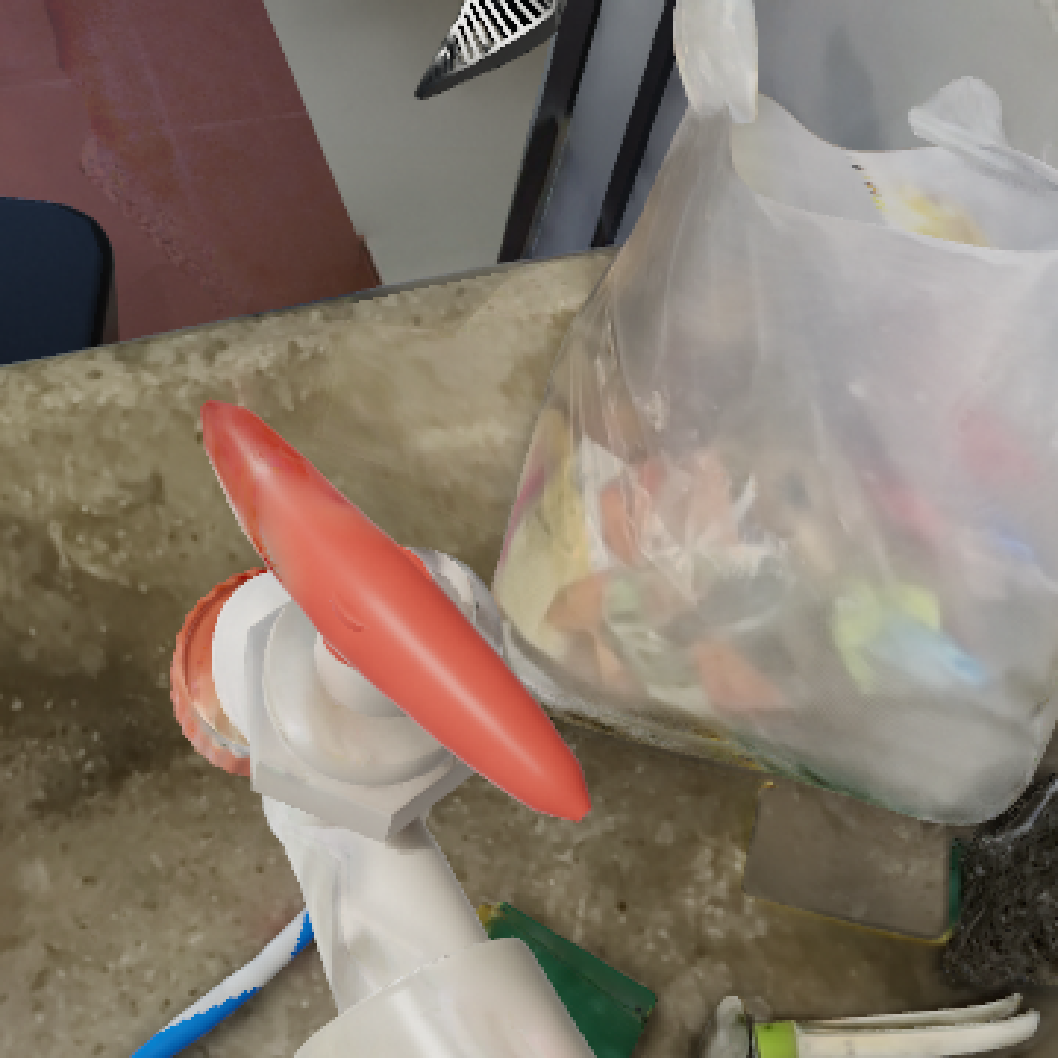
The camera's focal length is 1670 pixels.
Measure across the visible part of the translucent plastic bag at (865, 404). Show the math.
Actual span ≈ 33.6 cm
Opposite edges: (742, 767), (976, 80)
Span in pixels = √((976 - 742)² + (767 - 80)²) = 726 px
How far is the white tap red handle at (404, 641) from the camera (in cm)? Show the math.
Actual span ≈ 6.1 cm
Opposite edges: (204, 402), (550, 816)
Span in pixels = √((550 - 204)² + (816 - 402)²) = 540 px
Depth = focal length · actual span / span in pixels = 1670 · 6.1 / 540 = 18.9 cm
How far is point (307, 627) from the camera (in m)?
0.200
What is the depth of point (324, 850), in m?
0.213
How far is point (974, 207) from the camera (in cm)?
79.6
